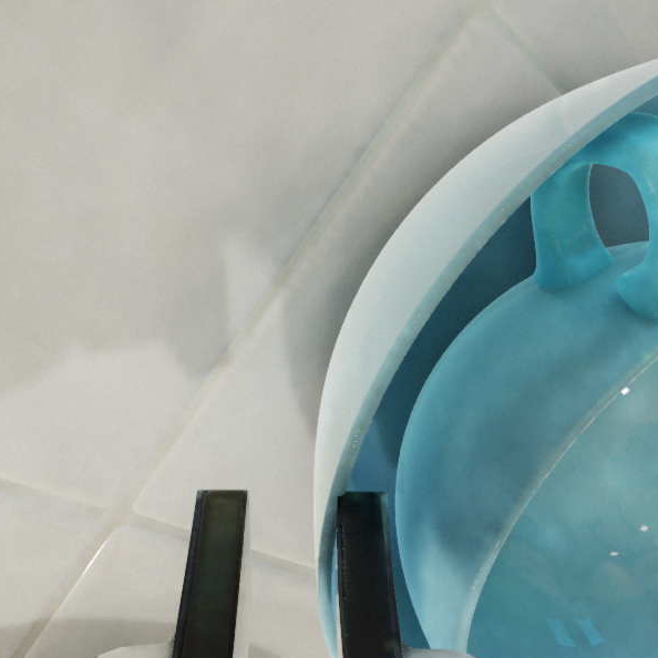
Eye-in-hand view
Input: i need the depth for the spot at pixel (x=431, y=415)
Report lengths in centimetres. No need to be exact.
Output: approx. 16 cm
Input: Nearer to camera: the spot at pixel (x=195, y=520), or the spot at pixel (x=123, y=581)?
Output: the spot at pixel (x=195, y=520)
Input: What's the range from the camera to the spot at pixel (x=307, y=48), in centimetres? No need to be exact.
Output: approx. 15 cm
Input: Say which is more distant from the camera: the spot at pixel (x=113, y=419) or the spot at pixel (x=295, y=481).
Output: the spot at pixel (x=295, y=481)
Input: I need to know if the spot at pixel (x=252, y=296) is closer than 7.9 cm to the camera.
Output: no
